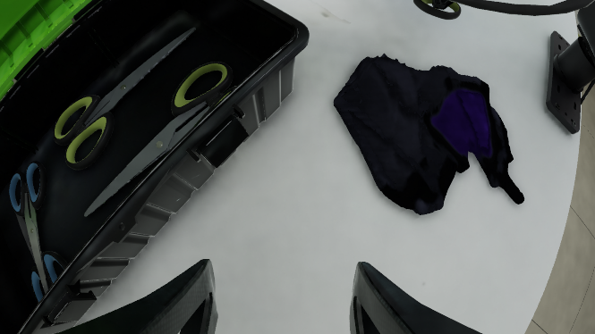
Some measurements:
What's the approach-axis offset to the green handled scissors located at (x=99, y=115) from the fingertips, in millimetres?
174 mm
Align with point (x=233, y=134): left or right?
left
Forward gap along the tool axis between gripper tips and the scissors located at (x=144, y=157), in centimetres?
14.8 cm
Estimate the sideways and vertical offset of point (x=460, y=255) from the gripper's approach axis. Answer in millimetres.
right: 159 mm, down: 92 mm
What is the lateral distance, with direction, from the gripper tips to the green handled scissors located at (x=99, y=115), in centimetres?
left: 19.2 cm
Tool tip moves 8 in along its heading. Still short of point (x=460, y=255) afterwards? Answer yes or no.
no
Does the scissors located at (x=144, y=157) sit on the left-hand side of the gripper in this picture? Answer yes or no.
yes
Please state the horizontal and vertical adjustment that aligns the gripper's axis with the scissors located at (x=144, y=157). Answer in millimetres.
left: 128 mm, down: 12 mm
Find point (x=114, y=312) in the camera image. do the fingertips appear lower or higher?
higher
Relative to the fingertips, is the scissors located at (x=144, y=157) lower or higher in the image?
higher
